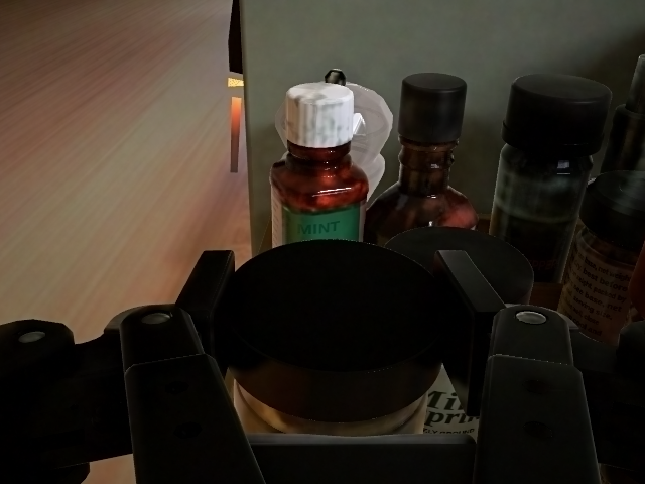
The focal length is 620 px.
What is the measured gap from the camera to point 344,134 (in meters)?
0.251

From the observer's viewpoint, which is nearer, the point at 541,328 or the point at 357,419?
the point at 541,328

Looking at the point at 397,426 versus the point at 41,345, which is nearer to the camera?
the point at 41,345

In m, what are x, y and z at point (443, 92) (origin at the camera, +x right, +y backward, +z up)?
(0.046, -0.238, 0.057)

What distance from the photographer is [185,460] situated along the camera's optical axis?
0.199ft

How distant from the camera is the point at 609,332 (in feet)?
0.890

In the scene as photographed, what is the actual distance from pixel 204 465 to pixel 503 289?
5.74 inches

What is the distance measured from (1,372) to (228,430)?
0.040 meters

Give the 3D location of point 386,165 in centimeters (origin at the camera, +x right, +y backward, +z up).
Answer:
(3.9, -37.9, 4.6)

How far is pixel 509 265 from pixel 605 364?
0.340 feet

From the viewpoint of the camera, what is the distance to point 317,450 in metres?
0.073

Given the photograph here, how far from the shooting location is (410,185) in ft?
0.858

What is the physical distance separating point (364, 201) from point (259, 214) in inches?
5.95

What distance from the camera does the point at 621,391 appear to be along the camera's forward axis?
0.097 meters

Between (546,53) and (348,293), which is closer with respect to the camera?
(348,293)

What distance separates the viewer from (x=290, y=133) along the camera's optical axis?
0.828 feet

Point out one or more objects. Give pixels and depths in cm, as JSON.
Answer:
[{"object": "slim cylindrical container", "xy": [637, 137], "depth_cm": 28.8}]

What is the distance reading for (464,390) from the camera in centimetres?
11.9
